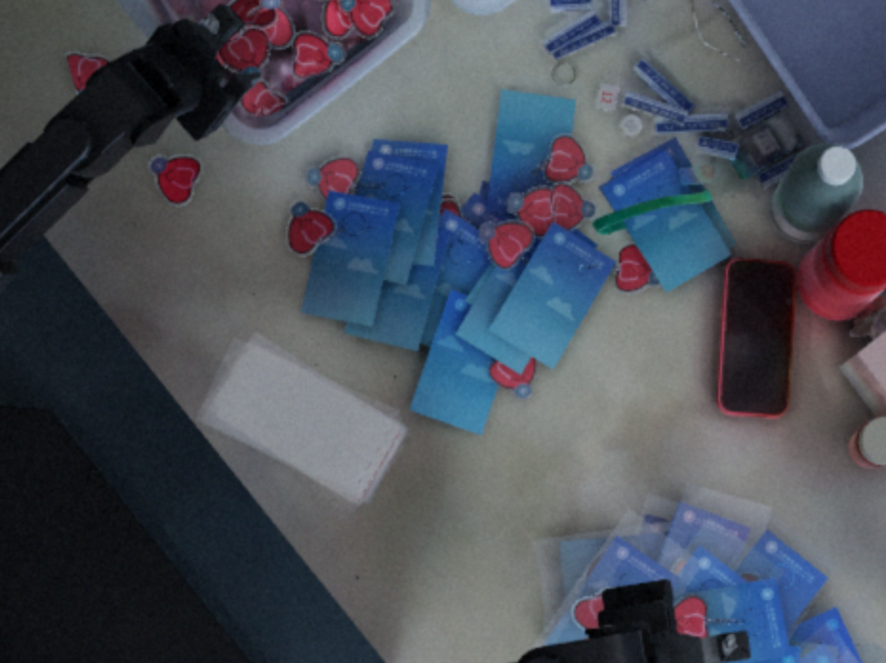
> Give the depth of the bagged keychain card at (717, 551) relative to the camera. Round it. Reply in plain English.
Close to 2.1 m.
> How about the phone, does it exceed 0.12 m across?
No
